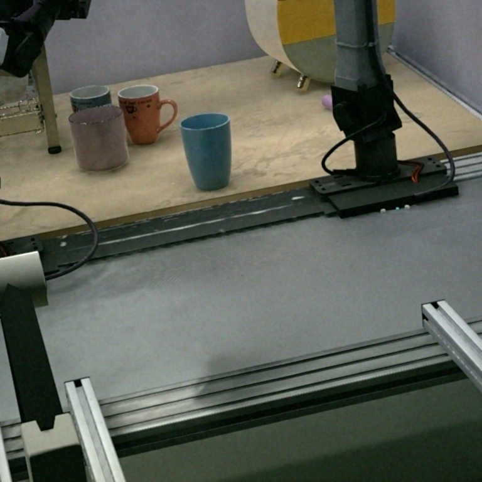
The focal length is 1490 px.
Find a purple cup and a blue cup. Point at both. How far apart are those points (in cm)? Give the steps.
Purple cup: at (109, 133), depth: about 240.6 cm
Blue cup: at (215, 171), depth: about 227.8 cm
Difference in the image plane: about 18.6 cm
Depth difference = 240.6 - 227.8 = 12.8 cm
Straight-line distance = sqrt(difference in the image plane^2 + depth difference^2) = sqrt(18.6^2 + 12.8^2) = 22.6 cm
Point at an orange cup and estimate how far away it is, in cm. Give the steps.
Location: (139, 110)
Opposite edges: (142, 85), (158, 139)
Size in the image = sqrt((158 - 142)^2 + (139 - 85)^2) = 56 px
Physical size: about 9.6 cm
Distance from the camera = focal length * physical size / size in the image = 1490 * 9.6 / 56 = 255.4 cm
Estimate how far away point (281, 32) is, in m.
2.639
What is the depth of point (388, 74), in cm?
218.3
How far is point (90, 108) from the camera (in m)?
2.473
